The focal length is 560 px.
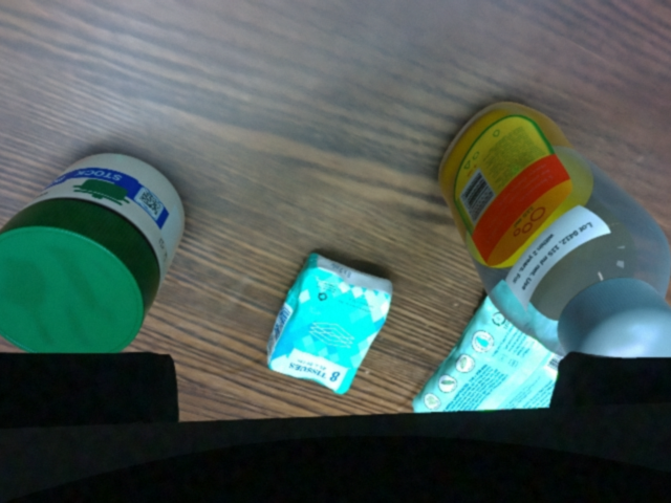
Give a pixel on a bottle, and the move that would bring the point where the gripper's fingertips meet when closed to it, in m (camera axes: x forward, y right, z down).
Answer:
(550, 250), offset (0.074, 0.063, -0.025)

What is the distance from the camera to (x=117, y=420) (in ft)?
0.24

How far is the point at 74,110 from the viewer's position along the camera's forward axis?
0.904 ft

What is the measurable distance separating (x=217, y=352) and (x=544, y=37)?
0.831 feet

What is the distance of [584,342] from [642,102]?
0.18 meters

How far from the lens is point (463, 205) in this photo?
0.803ft

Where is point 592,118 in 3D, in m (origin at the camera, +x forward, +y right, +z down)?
(0.281, 0.130, -0.067)

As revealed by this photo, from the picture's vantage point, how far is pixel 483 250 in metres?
0.21

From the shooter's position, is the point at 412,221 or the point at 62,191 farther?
the point at 412,221

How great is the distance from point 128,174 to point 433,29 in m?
0.16

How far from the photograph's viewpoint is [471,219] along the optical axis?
0.762 feet

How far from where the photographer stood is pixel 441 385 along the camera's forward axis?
1.157 ft

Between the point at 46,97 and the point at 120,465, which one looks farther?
the point at 46,97

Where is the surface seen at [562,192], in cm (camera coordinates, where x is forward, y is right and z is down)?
(18.5, 7.5, -2.0)

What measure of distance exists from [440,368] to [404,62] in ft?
0.63

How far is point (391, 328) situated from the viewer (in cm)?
34.4

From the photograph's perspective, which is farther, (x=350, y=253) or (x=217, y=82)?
(x=350, y=253)

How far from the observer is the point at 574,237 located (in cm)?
16.8
